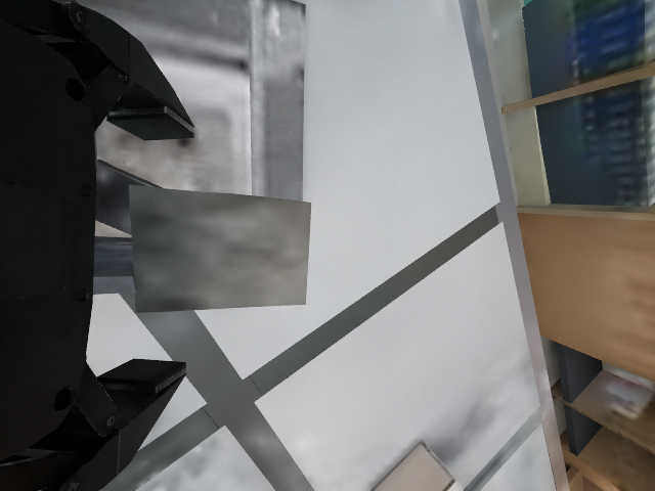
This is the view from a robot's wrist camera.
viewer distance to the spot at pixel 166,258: 147 millimeters
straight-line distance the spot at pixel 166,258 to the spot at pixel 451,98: 499 millimeters
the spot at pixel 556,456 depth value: 846 millimeters
